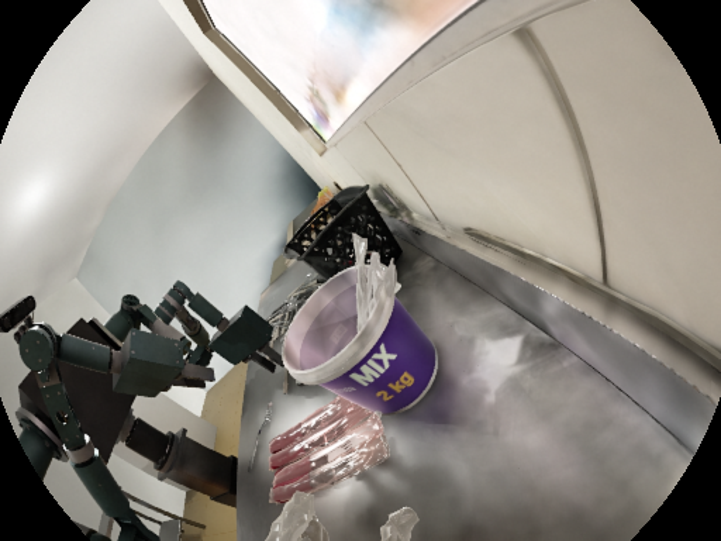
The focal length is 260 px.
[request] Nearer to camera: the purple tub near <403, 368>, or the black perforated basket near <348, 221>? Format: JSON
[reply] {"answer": "purple tub"}
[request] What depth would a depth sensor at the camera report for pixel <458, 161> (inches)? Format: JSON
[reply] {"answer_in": 9.8}
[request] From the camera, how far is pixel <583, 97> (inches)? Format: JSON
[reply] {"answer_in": 3.1}
